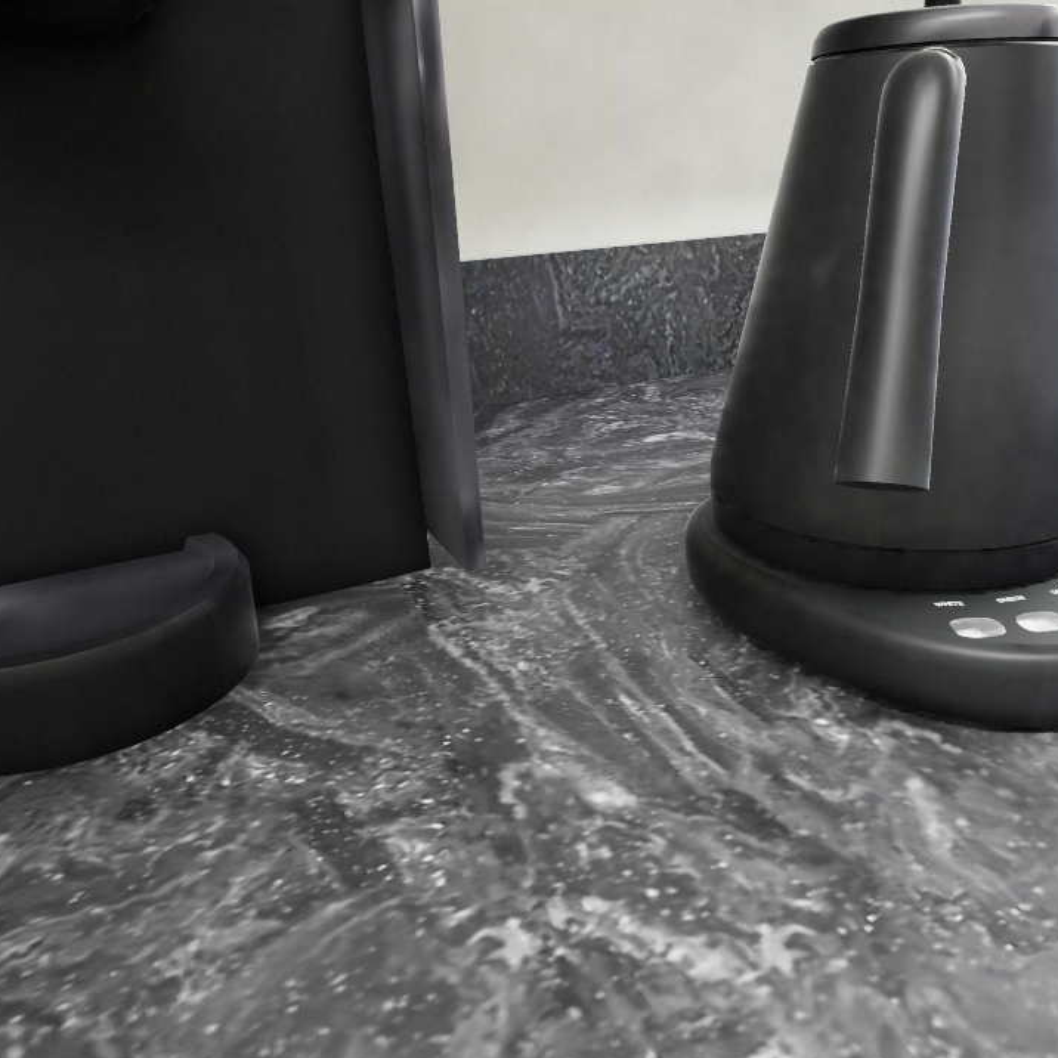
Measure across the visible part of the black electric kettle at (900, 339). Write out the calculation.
True span ≈ 16.1 cm
Edge pixels: (879, 50), (920, 590)
Apparent span = √((920 - 879)² + (590 - 50)²) = 542 px
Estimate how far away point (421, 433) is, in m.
0.375
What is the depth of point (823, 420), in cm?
29.6
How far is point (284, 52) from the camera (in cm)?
31.8
